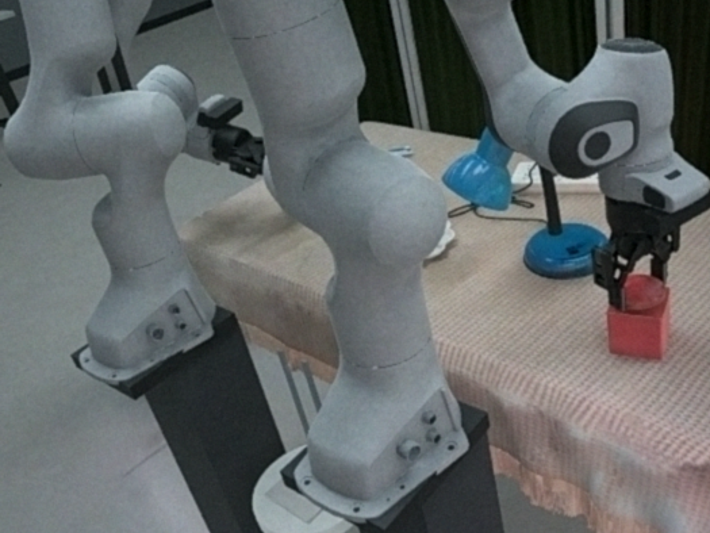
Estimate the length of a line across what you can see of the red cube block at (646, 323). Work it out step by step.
True span ≈ 8.2 cm
Opposite edges: (607, 323), (669, 323)
Span in the image = 669 - 607 = 62 px
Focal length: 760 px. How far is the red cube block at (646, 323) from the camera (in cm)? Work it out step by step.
Depth = focal length · true span / span in the image = 760 · 8.2 / 62 = 100.5 cm
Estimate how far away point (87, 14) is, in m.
1.022
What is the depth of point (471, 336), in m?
1.130
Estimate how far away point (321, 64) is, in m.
0.668
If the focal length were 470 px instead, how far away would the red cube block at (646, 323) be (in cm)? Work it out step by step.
Depth = focal length · true span / span in the image = 470 · 8.2 / 62 = 62.2 cm
